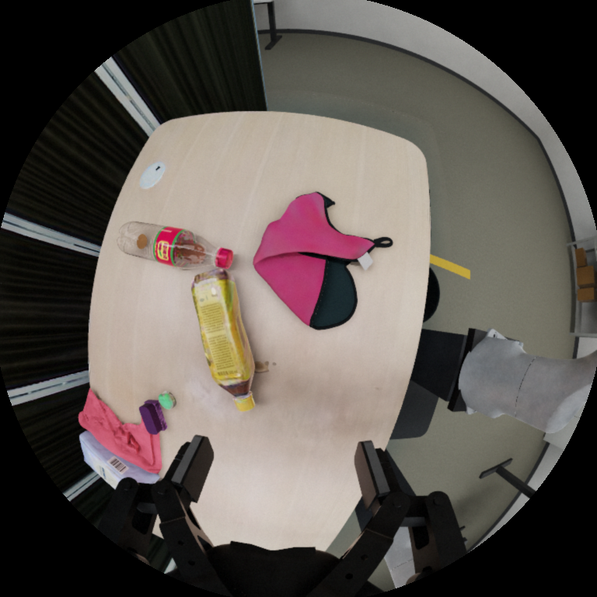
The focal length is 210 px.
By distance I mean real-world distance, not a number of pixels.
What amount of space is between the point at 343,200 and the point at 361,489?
37.8 centimetres

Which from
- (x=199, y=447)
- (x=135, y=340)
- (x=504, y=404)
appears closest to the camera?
(x=199, y=447)

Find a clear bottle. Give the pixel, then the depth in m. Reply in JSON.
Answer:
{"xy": [181, 249], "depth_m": 0.269}

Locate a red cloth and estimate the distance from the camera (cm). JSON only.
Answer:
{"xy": [140, 447], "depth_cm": 29.7}

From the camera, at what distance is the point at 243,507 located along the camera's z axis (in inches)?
11.89

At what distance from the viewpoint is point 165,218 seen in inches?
13.15

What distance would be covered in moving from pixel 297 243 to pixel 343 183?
0.531 feet

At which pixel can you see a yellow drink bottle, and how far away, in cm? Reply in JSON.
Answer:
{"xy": [227, 367], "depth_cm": 26.4}

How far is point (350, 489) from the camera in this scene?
1.004 ft

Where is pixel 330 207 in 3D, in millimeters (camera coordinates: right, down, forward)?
(55, -154, 334)

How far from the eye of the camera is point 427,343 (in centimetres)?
45.3

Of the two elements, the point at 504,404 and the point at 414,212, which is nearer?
the point at 504,404

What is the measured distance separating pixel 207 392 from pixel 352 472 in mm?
321

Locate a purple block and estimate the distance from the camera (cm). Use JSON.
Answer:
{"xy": [148, 413], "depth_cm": 27.9}

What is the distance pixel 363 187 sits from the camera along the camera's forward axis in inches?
13.24

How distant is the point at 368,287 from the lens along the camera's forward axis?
1.073 ft

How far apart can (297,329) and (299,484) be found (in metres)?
0.327

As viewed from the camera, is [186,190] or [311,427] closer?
[311,427]

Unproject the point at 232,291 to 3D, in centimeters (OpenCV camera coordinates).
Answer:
(-9.4, -0.9, 28.9)

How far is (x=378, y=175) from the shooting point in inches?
13.31

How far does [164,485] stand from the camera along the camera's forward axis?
0.176 ft
